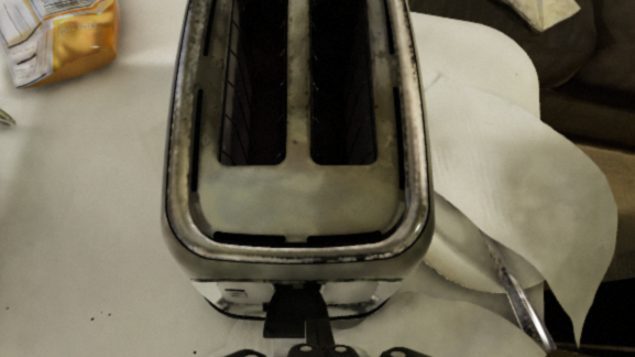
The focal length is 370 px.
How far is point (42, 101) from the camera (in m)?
0.413
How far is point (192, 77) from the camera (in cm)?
20.4
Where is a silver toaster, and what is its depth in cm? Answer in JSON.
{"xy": [320, 159], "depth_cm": 31.8}
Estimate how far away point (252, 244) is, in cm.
32.9
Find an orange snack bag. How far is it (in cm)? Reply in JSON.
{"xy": [47, 52], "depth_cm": 40.1}
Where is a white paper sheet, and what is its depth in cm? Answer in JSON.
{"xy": [506, 184], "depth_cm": 35.8}
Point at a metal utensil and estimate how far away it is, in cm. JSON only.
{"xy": [501, 263], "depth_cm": 33.1}
